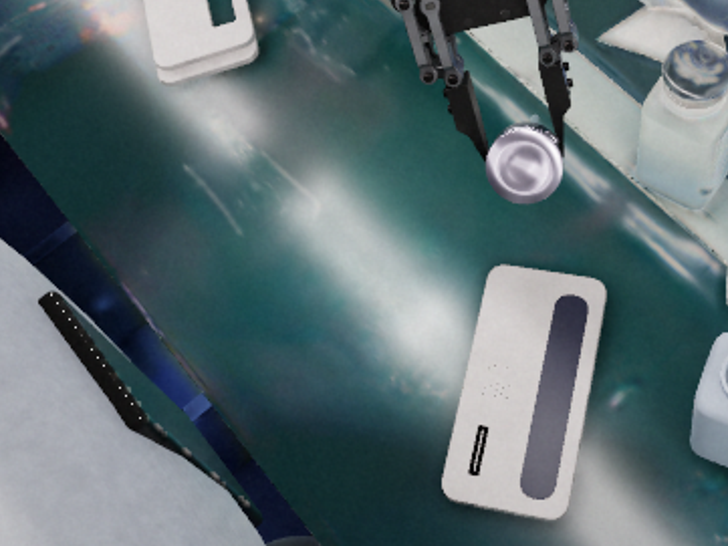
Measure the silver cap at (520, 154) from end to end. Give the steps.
True size ≈ 4.5 cm
Endpoints: (507, 127), (543, 199)
Size in the image = √((543 - 507)² + (199 - 127)²) = 80 px
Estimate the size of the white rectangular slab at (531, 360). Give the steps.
True size ≈ 16.0 cm
Endpoints: (501, 511), (549, 272)
Size in the image = √((549 - 501)² + (511 - 272)²) = 244 px
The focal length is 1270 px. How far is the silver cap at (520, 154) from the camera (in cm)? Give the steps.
Distance = focal length · true size / size in the image = 1270 · 4.5 / 80 = 71.4 cm
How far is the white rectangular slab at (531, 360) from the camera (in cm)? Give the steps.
Distance = focal length · true size / size in the image = 1270 · 16.0 / 244 = 83.3 cm
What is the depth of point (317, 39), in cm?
97.5
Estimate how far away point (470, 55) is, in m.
0.946
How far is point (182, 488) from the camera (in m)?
0.388
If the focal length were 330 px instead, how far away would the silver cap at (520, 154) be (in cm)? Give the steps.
Distance = focal length · true size / size in the image = 330 · 4.5 / 80 = 18.6 cm
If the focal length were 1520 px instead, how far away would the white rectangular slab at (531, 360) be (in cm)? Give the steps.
Distance = focal length · true size / size in the image = 1520 · 16.0 / 244 = 99.7 cm
